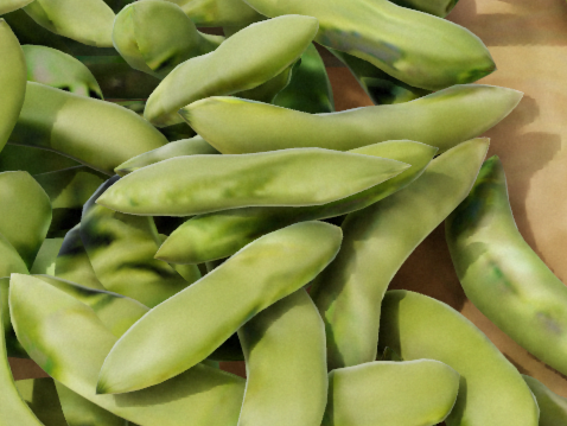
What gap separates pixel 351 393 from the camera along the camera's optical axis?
1.040 ft

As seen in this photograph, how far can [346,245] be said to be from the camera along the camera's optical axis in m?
0.341

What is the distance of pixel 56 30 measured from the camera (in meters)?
0.381

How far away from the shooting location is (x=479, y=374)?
1.061 feet

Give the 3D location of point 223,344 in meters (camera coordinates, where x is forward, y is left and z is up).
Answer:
(0.331, 0.009, -0.020)

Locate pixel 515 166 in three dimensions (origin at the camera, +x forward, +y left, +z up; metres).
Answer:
(0.388, -0.041, 0.008)

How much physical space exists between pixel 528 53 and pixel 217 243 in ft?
0.328

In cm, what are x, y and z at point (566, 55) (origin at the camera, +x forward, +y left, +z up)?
(40.8, -5.3, 3.0)

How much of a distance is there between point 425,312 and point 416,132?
0.033 metres

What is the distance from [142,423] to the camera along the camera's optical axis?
319mm

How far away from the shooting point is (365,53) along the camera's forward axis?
372mm

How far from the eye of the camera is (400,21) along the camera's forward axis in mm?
370

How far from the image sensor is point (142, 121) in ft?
1.187

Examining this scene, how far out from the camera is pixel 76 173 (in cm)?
36.7
